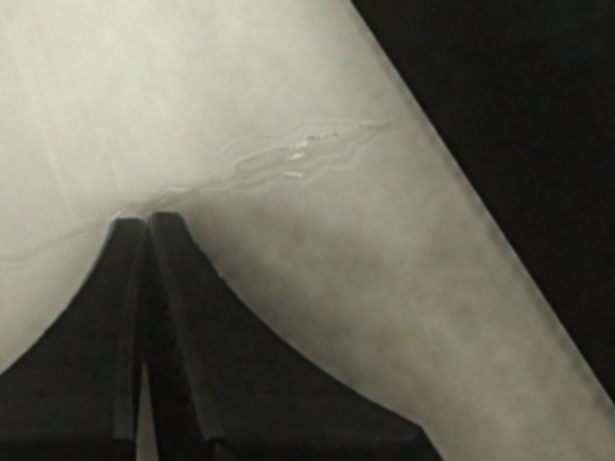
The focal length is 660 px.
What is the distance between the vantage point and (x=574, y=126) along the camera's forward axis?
199 mm

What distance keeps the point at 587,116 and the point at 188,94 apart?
10.8 centimetres

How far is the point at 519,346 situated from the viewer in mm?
146

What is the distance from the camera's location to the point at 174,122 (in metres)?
0.140

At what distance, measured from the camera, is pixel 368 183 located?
0.486 ft

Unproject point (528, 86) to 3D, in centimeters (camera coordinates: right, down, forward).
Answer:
(5.8, -4.2, 20.3)

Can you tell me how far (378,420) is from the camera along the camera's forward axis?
2.69 inches

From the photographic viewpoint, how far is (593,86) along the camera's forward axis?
0.613 ft

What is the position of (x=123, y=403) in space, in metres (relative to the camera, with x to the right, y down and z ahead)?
(-0.019, 0.017, 0.066)

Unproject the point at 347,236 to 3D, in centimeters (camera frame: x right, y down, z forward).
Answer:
(0.6, 0.0, 14.3)

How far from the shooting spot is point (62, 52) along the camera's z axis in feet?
0.453

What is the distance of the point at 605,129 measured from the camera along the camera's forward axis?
0.192 metres

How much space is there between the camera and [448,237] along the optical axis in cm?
15.0
